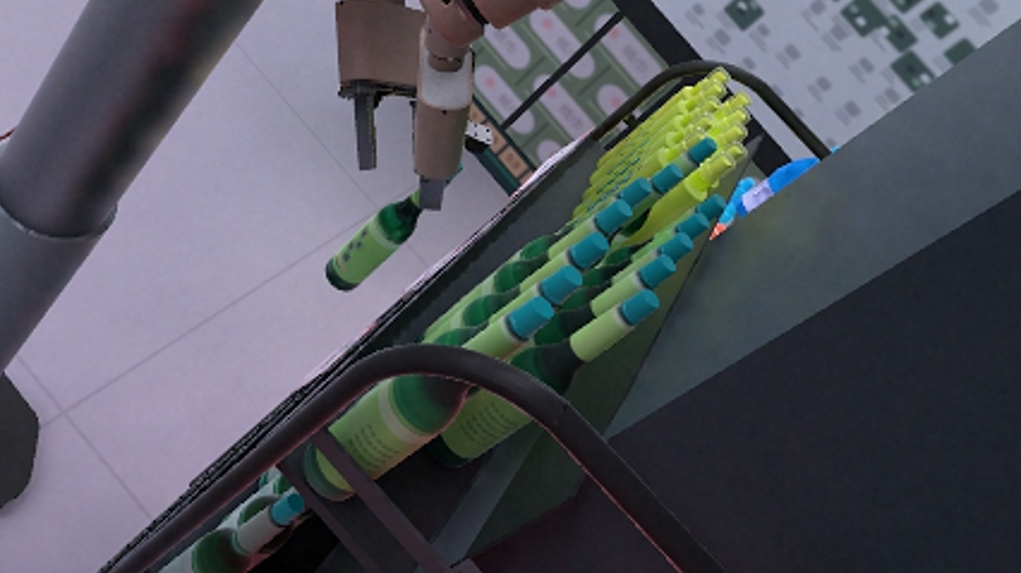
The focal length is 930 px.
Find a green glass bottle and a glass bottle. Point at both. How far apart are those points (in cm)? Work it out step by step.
Green glass bottle: pixel (363, 267), depth ≈ 112.0 cm
Glass bottle: pixel (226, 545), depth ≈ 75.8 cm
Difference in the image plane ≈ 21.5 cm
Depth difference = 112.0 − 75.8 = 36.2 cm
Total distance = √(difference in the image plane² + depth difference²) = √(21.5² + 36.2²) = 42.1 cm
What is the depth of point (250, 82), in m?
2.936
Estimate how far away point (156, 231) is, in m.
2.361
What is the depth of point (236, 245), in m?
2.501
